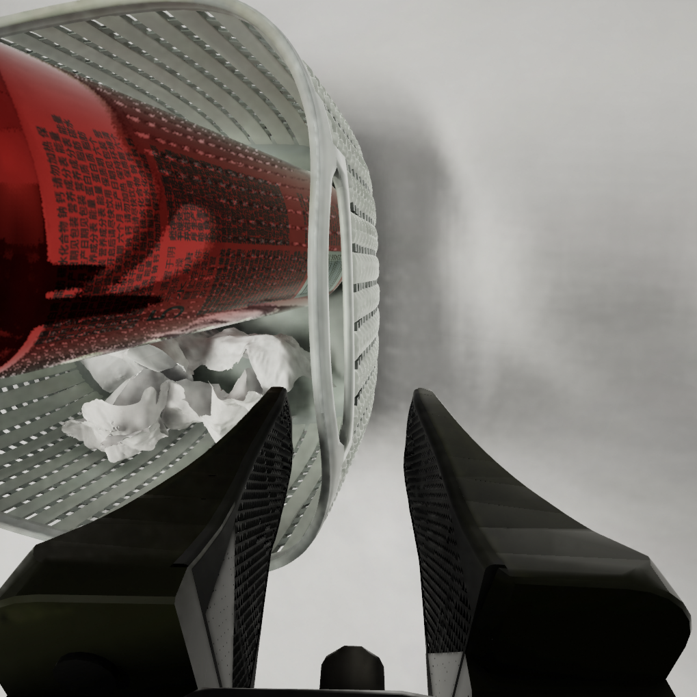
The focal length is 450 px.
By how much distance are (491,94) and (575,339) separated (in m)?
0.10

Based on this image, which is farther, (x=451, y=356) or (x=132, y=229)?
(x=451, y=356)

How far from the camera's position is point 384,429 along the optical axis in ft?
0.68

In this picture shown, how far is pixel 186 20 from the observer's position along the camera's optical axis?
111 mm

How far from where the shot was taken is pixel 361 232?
0.13 m

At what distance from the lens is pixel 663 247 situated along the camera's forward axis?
15.8 cm

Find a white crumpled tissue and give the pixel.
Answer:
[135, 419]

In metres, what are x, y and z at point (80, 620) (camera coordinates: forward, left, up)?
(0.049, 0.029, -0.029)

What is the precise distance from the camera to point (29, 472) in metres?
0.19

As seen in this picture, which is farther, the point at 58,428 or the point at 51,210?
the point at 58,428

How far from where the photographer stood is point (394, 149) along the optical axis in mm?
182

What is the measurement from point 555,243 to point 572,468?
89 mm

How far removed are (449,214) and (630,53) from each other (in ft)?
0.25

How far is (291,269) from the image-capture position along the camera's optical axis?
136 millimetres

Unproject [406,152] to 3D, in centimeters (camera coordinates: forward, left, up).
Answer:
(18.1, -2.3, 7.8)

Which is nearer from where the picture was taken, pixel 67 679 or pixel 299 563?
pixel 67 679

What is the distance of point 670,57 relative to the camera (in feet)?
0.48

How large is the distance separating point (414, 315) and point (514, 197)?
0.194 ft
